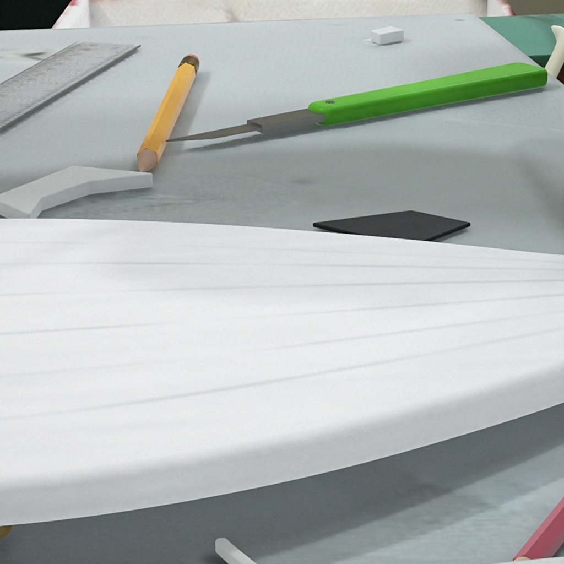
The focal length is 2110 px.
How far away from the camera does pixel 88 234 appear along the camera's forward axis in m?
0.640

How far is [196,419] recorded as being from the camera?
0.465 m

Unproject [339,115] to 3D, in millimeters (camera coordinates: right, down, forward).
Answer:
(22, -64, 813)

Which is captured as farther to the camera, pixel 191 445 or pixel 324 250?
pixel 324 250

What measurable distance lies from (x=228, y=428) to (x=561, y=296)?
144 millimetres

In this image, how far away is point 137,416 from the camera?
467mm

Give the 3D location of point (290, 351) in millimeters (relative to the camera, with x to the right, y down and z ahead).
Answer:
(2, 17, 518)

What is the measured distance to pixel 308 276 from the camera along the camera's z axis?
59.1 cm

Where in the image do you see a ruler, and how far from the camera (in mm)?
(61,75), 894 mm

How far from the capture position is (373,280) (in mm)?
587

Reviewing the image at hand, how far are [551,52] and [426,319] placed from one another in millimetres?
799

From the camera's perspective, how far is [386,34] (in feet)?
3.131

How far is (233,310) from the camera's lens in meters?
0.555

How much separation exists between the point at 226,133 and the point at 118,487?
1.201 feet

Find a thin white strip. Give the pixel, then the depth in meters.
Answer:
(224, 551), 0.455 meters

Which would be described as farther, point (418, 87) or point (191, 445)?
point (418, 87)

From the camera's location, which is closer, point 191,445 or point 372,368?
point 191,445

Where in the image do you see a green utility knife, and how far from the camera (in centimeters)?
(535, 76), 86.5 centimeters

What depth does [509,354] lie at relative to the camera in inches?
20.30

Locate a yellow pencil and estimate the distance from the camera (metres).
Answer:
(184, 76), 0.866 metres

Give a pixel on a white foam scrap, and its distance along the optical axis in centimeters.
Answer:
[33,202], 70.1 centimeters

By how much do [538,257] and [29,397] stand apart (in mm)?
191
